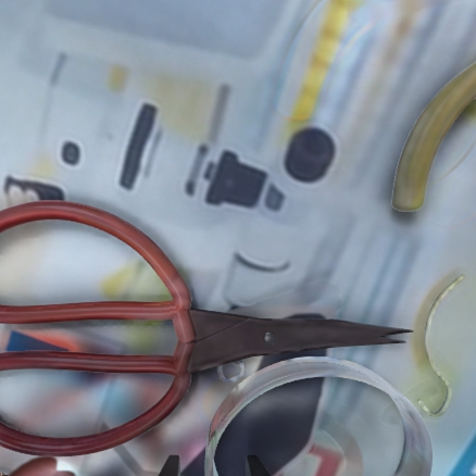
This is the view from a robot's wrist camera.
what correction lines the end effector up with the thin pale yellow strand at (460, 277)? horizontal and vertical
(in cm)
Right: 8.9 centimeters, then up: 7.4 centimeters.

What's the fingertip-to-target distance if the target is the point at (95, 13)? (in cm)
16.2 centimeters.

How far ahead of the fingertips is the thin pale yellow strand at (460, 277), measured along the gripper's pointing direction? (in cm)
0.7 centimeters.

